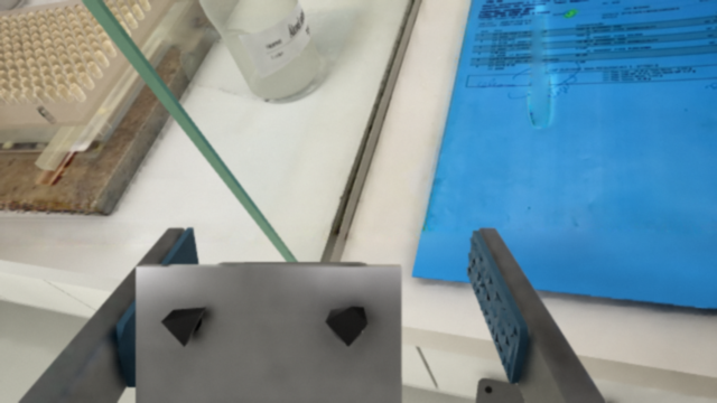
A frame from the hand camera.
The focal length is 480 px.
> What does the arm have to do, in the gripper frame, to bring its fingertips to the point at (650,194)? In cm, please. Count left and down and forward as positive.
-18.5, 2.8, 12.0
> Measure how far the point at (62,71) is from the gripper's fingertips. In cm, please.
44.1
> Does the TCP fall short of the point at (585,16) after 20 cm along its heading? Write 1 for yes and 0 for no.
1
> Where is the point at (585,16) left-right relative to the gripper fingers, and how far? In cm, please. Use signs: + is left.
-19.6
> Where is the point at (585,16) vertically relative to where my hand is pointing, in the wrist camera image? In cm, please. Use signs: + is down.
-6.6
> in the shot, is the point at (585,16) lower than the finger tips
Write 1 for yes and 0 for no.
0
